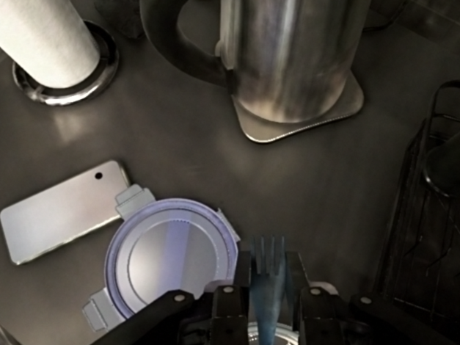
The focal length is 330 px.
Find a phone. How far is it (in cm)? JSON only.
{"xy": [25, 224], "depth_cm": 38.2}
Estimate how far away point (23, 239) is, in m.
0.38
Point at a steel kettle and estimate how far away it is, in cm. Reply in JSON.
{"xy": [282, 34], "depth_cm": 28.2}
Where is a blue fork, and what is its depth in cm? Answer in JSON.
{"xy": [270, 297], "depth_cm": 17.8}
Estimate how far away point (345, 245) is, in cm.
38.7
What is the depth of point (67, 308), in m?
0.36
